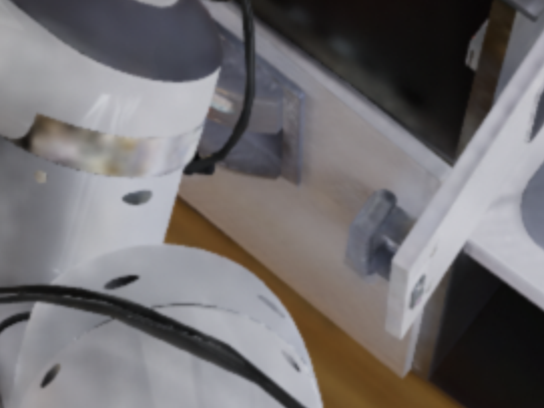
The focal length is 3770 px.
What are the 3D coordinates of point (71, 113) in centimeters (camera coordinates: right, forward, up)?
(-8.0, 151.0, 3.6)

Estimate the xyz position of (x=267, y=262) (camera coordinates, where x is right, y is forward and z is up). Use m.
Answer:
(-0.002, 2.356, -0.036)

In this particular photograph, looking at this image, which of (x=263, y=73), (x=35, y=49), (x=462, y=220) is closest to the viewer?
(x=35, y=49)

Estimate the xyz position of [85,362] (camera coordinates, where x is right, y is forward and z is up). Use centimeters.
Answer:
(-6.4, 129.4, -5.4)

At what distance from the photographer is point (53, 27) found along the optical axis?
1.508 meters

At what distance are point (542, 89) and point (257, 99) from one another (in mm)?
341

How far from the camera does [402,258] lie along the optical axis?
5.124 feet

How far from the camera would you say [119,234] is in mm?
1540

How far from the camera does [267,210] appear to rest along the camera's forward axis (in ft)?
7.296

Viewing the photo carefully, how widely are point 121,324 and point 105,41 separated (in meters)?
0.228

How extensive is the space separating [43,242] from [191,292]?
0.226 meters

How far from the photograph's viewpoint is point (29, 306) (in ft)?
5.034

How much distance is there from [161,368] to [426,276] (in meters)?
0.378

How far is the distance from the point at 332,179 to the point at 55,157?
531 mm

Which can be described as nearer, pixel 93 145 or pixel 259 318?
pixel 259 318

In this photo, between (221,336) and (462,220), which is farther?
(462,220)

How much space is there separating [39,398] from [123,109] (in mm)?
233

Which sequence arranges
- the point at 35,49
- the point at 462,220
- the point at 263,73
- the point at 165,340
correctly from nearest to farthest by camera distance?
the point at 165,340 → the point at 35,49 → the point at 462,220 → the point at 263,73

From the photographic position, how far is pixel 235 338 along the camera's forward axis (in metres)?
1.299

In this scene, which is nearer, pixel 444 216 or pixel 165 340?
pixel 165 340

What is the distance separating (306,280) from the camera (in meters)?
2.316

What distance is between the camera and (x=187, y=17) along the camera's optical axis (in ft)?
5.013

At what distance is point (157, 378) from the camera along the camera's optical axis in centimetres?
127.3
